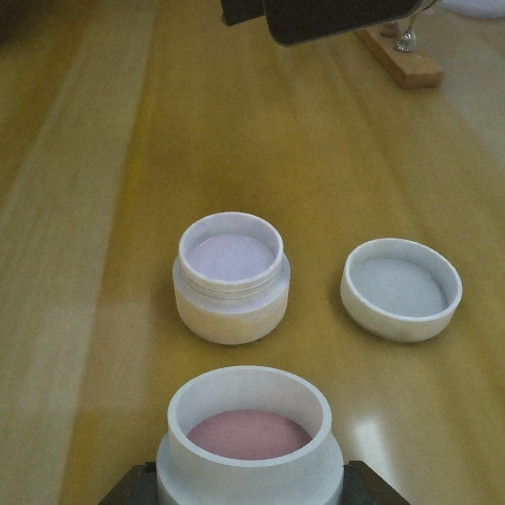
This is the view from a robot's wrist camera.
Q: What's the left-right and up-down distance between where the gripper is pointing and the white lid at pixel (386, 275) in metres? A rough figure will do.
A: 0.05m right and 0.02m up to line up with the white lid at pixel (386, 275).
Q: How far must you still advance to be level with the wooden nail tip stand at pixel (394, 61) in metres? A rough figure will do.
A: Estimated 0.20m.
Q: From the wrist camera, does the wooden nail tip stand show up left or right of the gripper?
A: Looks like right.
Q: Tell me the distance from the camera to the white lid at pixel (386, 275). [metres] A rough figure will do.
A: About 0.15m.
Q: Along the approach direction, how far is the open white gel pot at pixel (214, 255) past the fingertips in metres? A rough figure will do.
A: 0.06m along the approach axis.
Q: How far left or right of the fingertips is the open white gel pot at pixel (214, 255) in metres? A rough figure will do.
A: Maybe 0.01m left.
